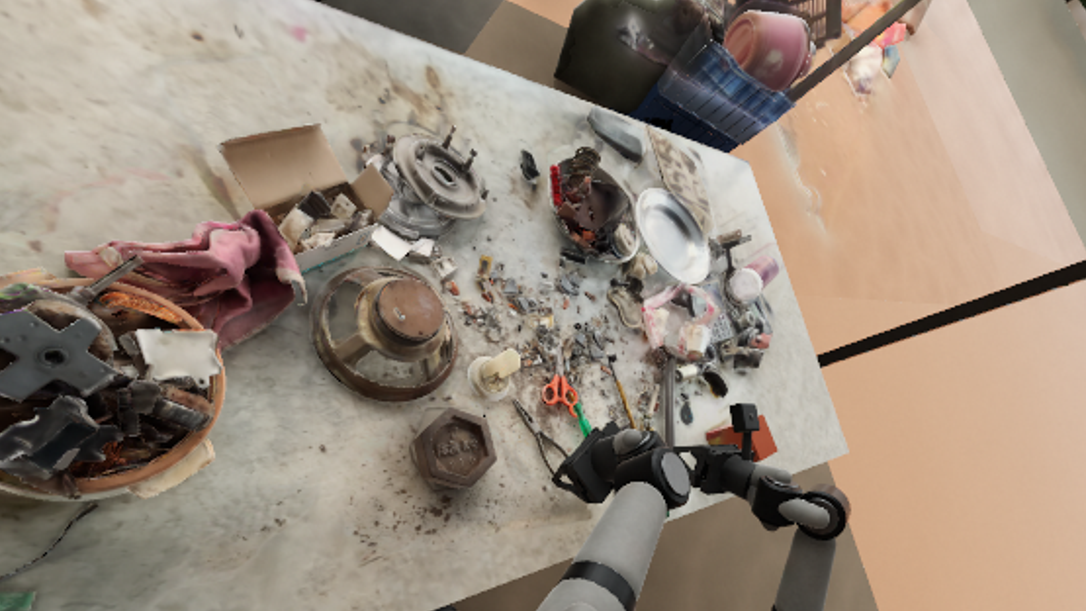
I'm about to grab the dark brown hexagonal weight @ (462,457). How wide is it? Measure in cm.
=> Roughly 10.6 cm.
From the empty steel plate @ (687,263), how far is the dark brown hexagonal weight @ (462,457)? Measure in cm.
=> Roughly 78.2 cm.
